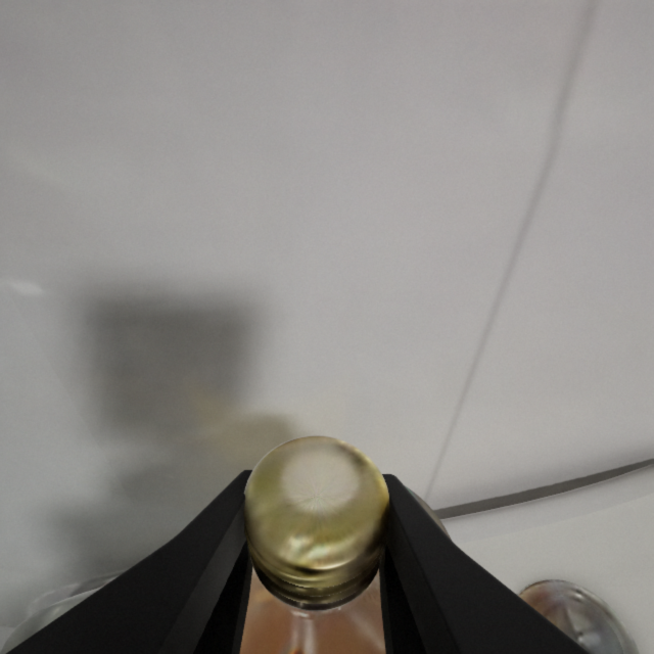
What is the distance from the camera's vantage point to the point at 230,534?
8.3 cm

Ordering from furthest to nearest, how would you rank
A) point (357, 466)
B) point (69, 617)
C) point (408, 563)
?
1. point (357, 466)
2. point (408, 563)
3. point (69, 617)

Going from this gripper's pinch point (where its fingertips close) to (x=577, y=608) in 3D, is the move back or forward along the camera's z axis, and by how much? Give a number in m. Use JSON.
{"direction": "forward", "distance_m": 0.102}

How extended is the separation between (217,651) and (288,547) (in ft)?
0.074

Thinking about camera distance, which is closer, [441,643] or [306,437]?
[441,643]

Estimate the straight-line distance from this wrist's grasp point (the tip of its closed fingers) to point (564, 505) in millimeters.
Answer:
192

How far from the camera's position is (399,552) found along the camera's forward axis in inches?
3.35

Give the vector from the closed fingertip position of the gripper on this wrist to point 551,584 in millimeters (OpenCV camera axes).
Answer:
(102, 76, 109)

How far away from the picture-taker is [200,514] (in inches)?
3.38

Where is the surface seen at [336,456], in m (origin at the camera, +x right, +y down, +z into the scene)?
(0.002, 0.026, 0.100)

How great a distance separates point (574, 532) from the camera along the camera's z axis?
24.2 cm

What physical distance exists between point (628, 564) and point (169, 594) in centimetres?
24.6

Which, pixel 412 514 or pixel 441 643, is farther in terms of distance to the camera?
pixel 412 514

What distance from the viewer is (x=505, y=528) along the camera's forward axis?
24.3cm

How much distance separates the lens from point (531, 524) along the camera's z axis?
0.245 metres

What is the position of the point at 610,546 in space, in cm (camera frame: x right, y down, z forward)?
(13.5, 10.4, 23.8)

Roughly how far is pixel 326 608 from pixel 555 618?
0.165m

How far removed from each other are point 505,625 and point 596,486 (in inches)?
9.58

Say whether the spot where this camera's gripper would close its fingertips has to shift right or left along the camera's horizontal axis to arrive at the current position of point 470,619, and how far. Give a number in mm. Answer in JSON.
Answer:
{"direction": "right", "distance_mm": 19}

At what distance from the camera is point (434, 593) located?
0.064 meters

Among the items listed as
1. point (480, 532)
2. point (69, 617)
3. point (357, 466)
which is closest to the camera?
point (69, 617)

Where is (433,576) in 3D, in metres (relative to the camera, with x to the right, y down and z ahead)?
(0.014, 0.034, 0.068)

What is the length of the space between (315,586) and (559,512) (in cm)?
20.6

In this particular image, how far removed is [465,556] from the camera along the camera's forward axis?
74 millimetres

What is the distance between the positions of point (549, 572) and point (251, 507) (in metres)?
0.196

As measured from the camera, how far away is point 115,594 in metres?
0.062

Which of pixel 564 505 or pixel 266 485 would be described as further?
pixel 564 505
